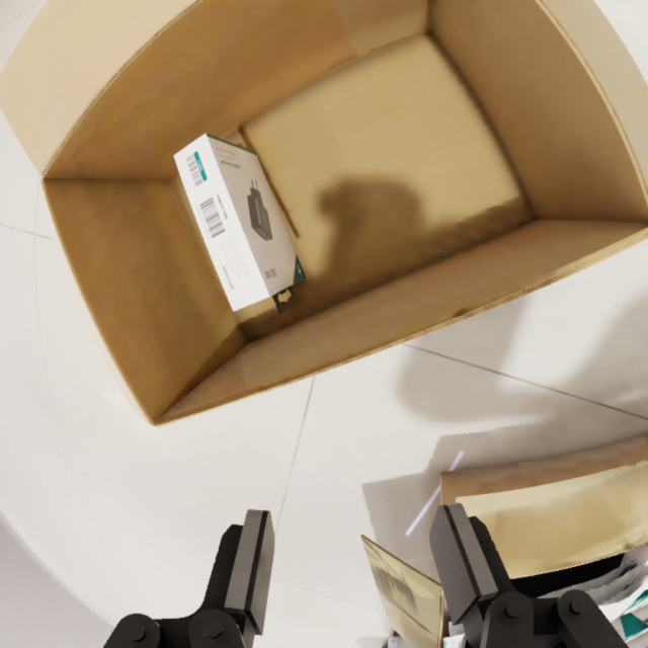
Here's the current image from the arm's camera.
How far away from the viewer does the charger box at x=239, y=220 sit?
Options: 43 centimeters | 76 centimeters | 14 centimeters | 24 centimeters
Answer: 24 centimeters
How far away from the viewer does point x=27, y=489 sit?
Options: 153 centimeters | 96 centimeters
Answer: 96 centimeters
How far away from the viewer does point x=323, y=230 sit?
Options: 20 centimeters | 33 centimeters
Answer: 33 centimeters
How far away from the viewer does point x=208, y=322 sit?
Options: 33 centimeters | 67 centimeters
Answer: 33 centimeters
